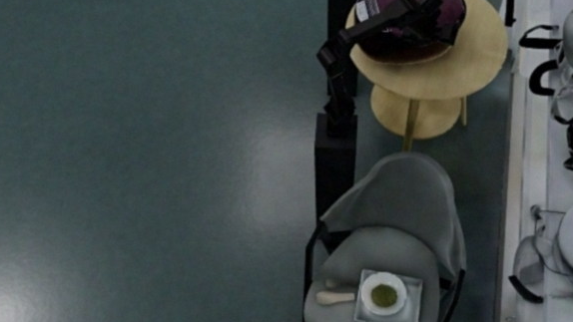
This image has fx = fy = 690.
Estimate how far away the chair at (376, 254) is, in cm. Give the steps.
True size ≈ 50.4 cm
Opposite edges: (313, 231), (462, 287)
Apparent size = √((462 - 313)² + (287 - 231)²) = 159 px
Distance from the camera = focal length × true size / apparent size = 690 × 50.4 / 159 = 218.7 cm
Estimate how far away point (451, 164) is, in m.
3.123
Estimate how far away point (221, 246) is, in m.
2.861
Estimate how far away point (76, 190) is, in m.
2.975
